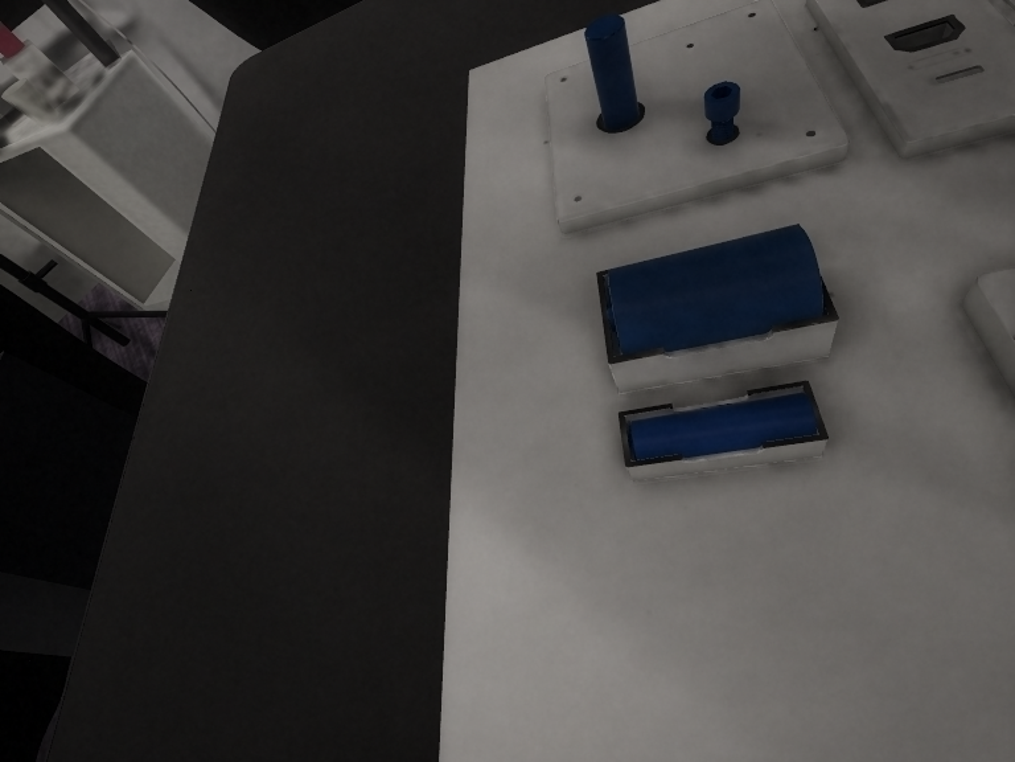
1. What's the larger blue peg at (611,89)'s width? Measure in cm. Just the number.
1.6
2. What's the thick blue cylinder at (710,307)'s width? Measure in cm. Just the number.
3.0
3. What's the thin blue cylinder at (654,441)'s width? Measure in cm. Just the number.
1.4
